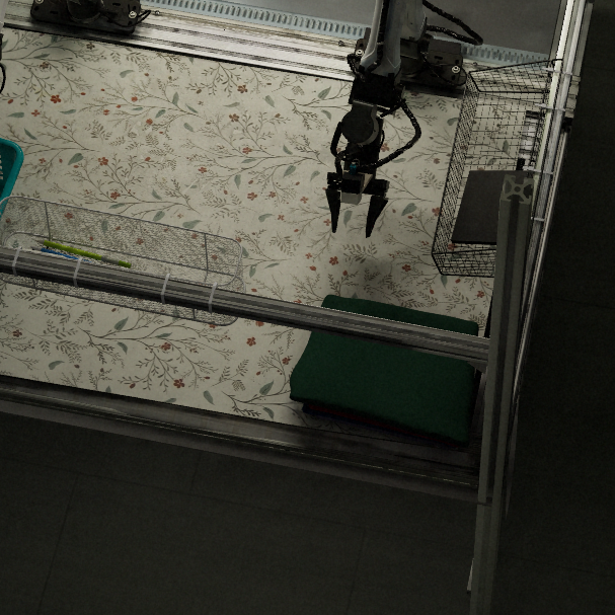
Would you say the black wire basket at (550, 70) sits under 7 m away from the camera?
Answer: yes
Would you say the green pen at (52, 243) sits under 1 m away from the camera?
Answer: no
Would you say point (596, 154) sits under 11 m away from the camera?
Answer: yes
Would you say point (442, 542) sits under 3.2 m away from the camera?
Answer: no
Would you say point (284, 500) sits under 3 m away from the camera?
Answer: no
